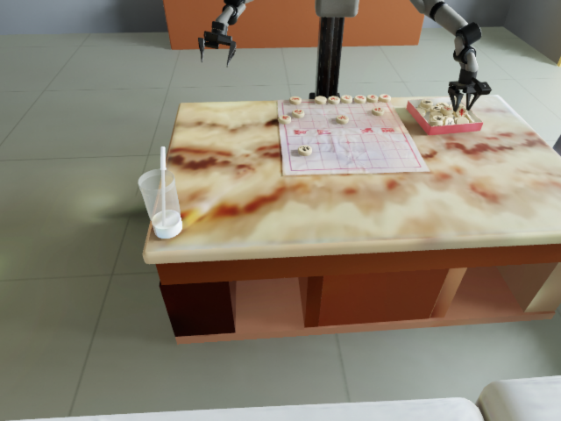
camera-to-spot at pixel (414, 3) distance (feet) = 5
the clear cup at (166, 211)-the chess board sheet at (330, 155) closer to camera = clear cup
the red box at (413, 106) depth (from camera) (feet) = 5
the spot at pixel (321, 166) camera range (feet) = 4
